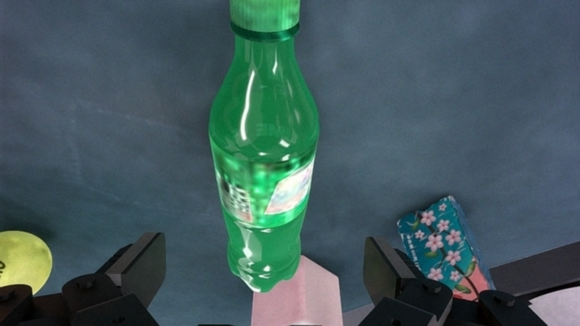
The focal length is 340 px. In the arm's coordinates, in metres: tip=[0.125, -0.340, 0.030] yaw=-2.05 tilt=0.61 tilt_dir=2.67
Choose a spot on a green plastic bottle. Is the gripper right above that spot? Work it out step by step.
Green plastic bottle: at (252, 108)
Going straight down, the gripper lands at: (269, 176)
Offset right in the image ≈ -0.009 m
Offset up in the image ≈ 0.036 m
Image right, in the arm's axes = (cos(yaw), sin(yaw)) = (cos(-2.05), sin(-2.05)) = (-0.461, -0.887)
Image up, in the arm's axes = (-sin(yaw), cos(yaw)) = (0.887, -0.461)
Move = offset right × image right + offset up × image up = -0.009 × (-0.461, -0.887) + 0.036 × (0.887, -0.461) = (0.036, -0.009) m
Goal = tip + move = (0.125, -0.340) + (0.036, -0.009) = (0.161, -0.349) m
Distance to move = √(0.036² + (-0.009)²) = 0.037 m
Lined up (within 0.02 m)? 0.037 ≥ 0.02, so no
